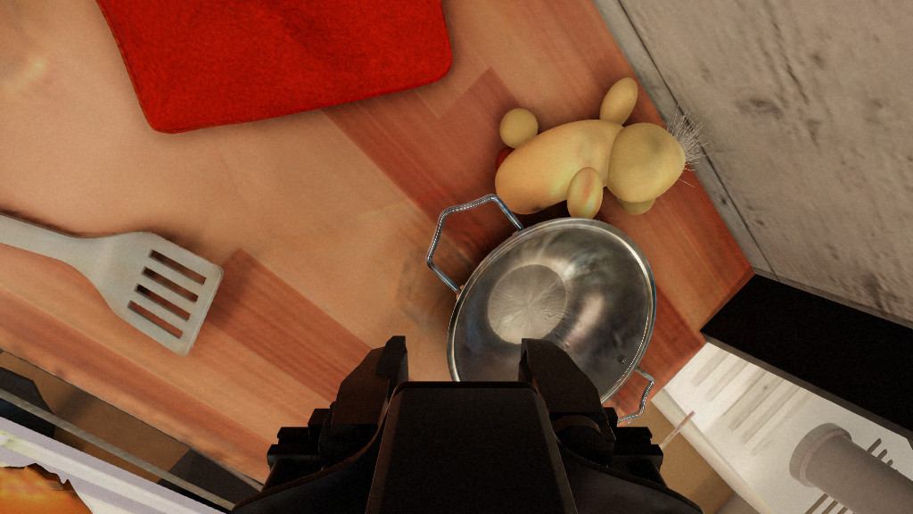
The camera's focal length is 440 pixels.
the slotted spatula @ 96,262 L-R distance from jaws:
126 mm left
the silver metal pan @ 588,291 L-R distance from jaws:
61 mm right
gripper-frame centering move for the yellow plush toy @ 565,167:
40 mm right; 62 mm up
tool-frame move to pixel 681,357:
125 mm right; 49 mm down; 84 mm forward
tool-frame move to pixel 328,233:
53 mm left; 38 mm up; 33 mm forward
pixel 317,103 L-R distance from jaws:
51 mm left
